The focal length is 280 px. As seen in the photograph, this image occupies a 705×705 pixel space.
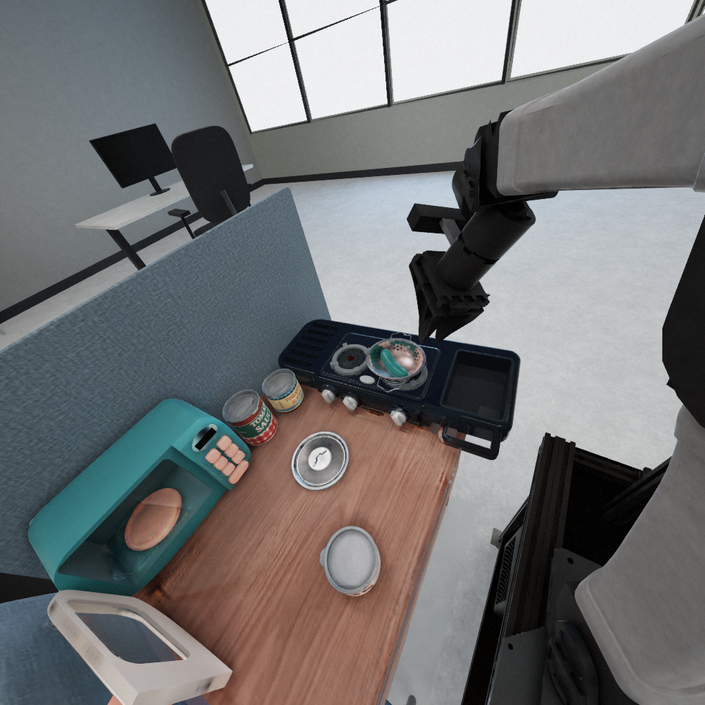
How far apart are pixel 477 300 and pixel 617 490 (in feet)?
1.175

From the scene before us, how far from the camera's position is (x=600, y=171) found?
13.9 cm

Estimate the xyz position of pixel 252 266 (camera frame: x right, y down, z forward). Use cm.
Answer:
(-18.9, -16.1, 52.4)

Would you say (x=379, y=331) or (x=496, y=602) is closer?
(x=379, y=331)

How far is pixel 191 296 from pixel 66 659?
0.503 metres

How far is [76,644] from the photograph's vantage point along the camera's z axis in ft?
0.766

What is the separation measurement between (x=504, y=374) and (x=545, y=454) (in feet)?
0.462

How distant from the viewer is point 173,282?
411 mm

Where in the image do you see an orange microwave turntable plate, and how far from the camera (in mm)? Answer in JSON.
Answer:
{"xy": [161, 503], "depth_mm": 429}

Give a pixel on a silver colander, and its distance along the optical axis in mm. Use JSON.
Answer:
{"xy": [405, 362], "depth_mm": 494}

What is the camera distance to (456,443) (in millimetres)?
409

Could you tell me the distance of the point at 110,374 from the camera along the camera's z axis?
0.369 metres

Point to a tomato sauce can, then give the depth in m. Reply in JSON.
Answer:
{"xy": [255, 436], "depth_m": 0.484}

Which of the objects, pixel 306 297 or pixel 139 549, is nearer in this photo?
pixel 139 549

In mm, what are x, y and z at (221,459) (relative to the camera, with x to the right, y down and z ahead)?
(-192, 157, 408)

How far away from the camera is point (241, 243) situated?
493mm

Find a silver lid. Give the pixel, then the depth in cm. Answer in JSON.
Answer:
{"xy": [312, 471], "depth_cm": 44.9}

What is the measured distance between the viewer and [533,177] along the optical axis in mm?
191

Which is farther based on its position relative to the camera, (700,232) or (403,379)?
(403,379)

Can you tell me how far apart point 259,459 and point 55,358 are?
0.996 feet

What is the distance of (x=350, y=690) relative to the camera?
0.284 meters
